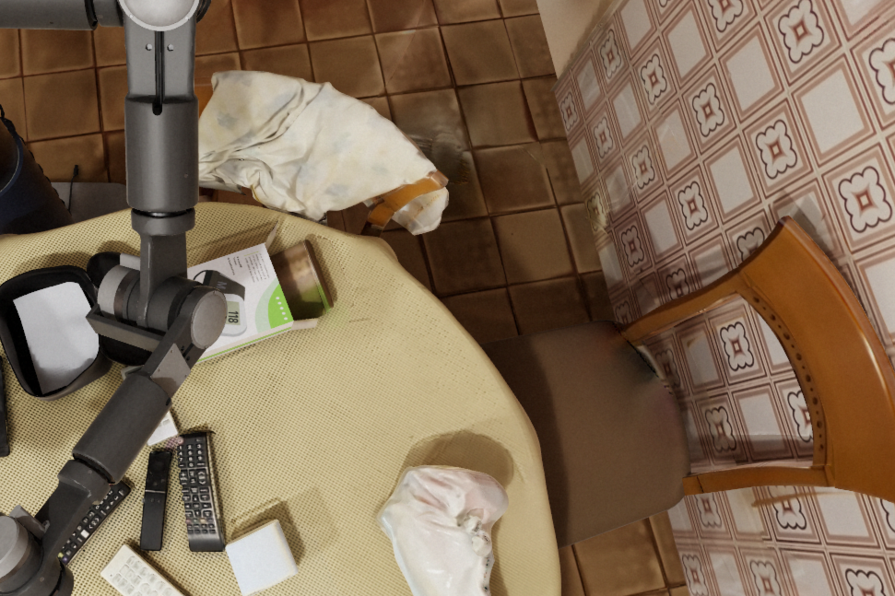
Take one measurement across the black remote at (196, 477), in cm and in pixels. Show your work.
Actual size ≈ 16.8 cm
Opposite edges: (190, 433), (207, 551)
Size in the image = √((207 − 190)² + (551 − 433)²) = 119 px
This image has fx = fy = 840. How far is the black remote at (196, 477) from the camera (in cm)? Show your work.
Distance = focal length × actual size / size in the image = 840 × 16.8 / 119 = 118.6 cm
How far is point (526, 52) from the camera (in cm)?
248.1
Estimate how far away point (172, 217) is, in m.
0.949
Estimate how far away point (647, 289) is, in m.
2.038
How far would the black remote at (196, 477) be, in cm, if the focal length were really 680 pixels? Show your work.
Distance = focal length × actual size / size in the image = 680 × 16.8 / 119 = 96.0 cm
